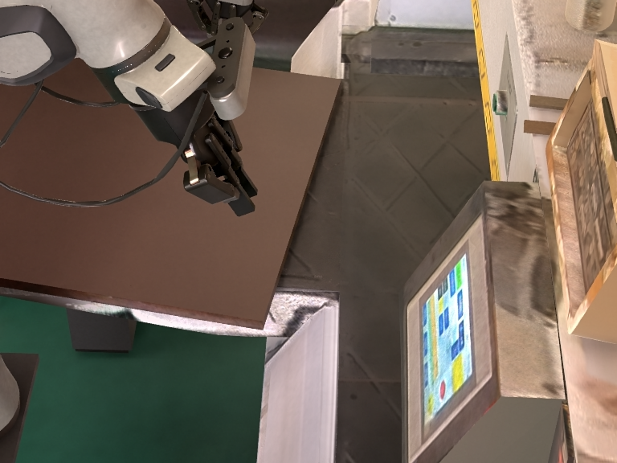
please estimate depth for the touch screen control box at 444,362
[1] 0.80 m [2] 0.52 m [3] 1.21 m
3
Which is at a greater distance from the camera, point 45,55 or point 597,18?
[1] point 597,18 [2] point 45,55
1
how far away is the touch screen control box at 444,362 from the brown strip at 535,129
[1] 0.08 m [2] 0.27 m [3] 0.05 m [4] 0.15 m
2
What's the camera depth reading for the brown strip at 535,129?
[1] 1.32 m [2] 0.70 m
1
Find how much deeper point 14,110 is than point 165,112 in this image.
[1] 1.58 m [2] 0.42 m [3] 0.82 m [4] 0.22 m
3
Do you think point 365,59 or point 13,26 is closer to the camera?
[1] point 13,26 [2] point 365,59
1
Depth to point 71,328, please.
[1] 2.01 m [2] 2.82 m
2
